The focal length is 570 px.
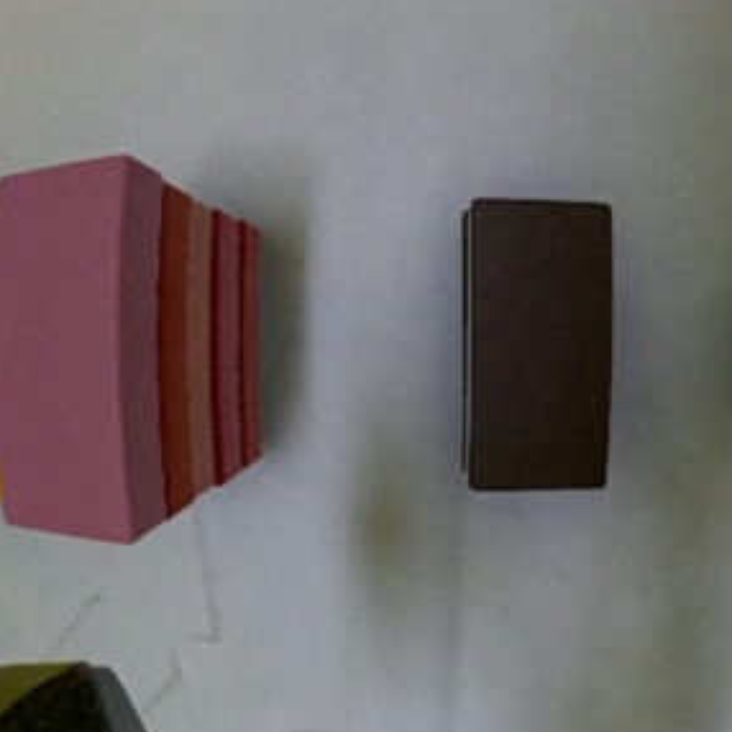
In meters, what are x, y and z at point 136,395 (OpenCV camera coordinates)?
(-0.036, 0.004, 0.084)

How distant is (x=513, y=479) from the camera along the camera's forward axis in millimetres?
111

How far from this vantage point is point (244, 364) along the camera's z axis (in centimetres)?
13.3

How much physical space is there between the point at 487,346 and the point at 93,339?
72mm

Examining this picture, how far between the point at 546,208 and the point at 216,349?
0.241ft

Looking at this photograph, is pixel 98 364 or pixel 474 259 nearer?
pixel 98 364

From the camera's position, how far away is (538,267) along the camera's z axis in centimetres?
10.7

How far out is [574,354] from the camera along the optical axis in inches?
4.23

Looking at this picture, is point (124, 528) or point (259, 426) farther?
point (259, 426)

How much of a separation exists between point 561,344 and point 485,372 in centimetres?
1.6

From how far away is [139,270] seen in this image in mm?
84

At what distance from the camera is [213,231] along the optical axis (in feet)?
0.38

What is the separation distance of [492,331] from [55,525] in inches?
3.45

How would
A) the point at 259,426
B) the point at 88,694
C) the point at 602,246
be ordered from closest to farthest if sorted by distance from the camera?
the point at 88,694
the point at 602,246
the point at 259,426

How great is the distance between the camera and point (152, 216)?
87 millimetres

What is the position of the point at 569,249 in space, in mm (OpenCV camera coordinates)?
(40, -23, 106)

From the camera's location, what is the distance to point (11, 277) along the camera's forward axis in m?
0.08
